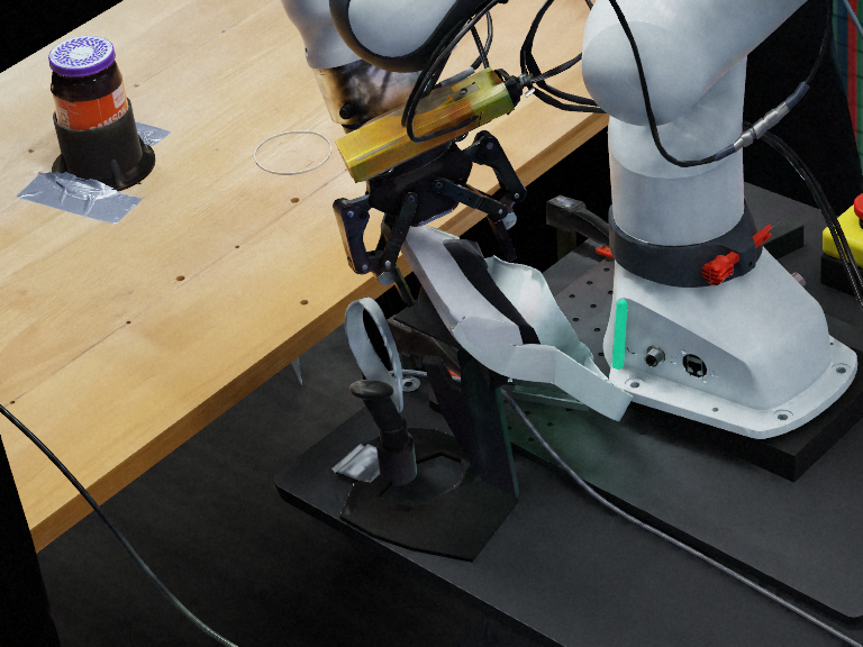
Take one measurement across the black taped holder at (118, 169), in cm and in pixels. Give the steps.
True size ~ 9.3 cm
Edges: (57, 157), (143, 141)
Size in pixels = sqrt((143 - 57)**2 + (157 - 141)**2) = 87 px
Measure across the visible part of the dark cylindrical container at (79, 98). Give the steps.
True size ~ 7.2 cm
Edges: (53, 103), (124, 90)
Size in pixels = sqrt((124 - 53)**2 + (103 - 90)**2) = 72 px
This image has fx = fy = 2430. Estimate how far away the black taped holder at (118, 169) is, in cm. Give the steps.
Distance = focal length * true size / size in pixels = 2430 * 9.3 / 87 = 259.8 cm
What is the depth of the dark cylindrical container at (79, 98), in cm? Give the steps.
Distance = focal length * true size / size in pixels = 2430 * 7.2 / 72 = 243.0 cm
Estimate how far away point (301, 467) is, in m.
2.105
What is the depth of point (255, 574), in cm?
325.0
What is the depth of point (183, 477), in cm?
342.3
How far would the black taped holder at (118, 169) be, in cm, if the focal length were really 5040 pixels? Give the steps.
Distance = focal length * true size / size in pixels = 5040 * 9.3 / 87 = 538.8 cm
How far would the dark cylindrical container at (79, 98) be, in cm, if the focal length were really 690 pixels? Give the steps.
Distance = focal length * true size / size in pixels = 690 * 7.2 / 72 = 69.0 cm
